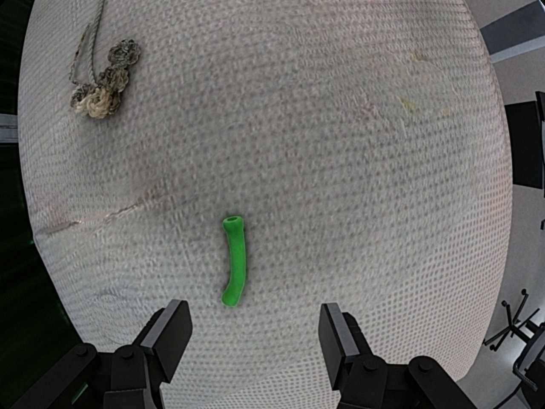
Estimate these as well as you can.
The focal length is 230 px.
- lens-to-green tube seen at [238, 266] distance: 18.1 centimetres
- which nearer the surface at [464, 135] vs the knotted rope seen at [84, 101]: The knotted rope seen at [84, 101]
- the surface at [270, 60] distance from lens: 16.3 centimetres
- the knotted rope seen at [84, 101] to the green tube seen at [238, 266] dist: 19.9 centimetres
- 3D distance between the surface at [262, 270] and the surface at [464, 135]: 24.3 centimetres
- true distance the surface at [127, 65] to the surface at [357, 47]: 20.5 centimetres
